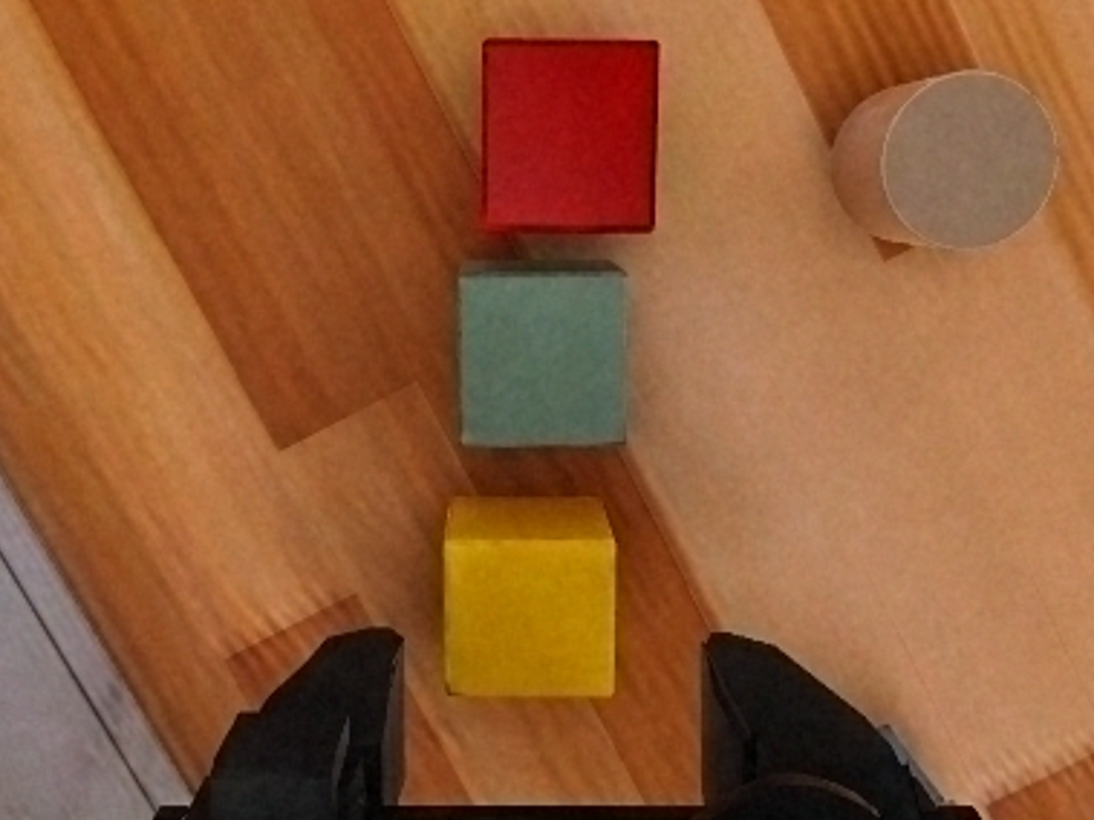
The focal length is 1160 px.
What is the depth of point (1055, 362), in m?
0.22
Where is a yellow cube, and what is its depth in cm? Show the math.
Location: (547, 616)
Opposite edges: (529, 496), (529, 695)
Size in the image = 695 - 496 = 199 px
Actual size ~ 3.7 cm
Depth = focal length * actual size / size in the image = 1160 * 3.7 / 199 = 21.6 cm
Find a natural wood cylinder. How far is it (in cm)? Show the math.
Location: (974, 134)
Opposite edges: (832, 160), (1056, 160)
Size in the image = 1056 - 832 = 224 px
Actual size ~ 3.8 cm
Depth = focal length * actual size / size in the image = 1160 * 3.8 / 224 = 19.7 cm
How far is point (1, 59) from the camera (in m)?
0.21
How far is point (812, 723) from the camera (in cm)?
14.5
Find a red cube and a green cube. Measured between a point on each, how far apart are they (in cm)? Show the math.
Red cube: at (584, 163), depth ~ 18.8 cm
Green cube: at (564, 373), depth ~ 19.3 cm
Difference in the image plane ~ 3.5 cm
Depth difference = 19.3 - 18.8 = 0.5 cm
Straight-line distance = sqrt(difference in the image plane**2 + depth difference**2) = sqrt(3.5**2 + 0.5**2) = 3.5 cm
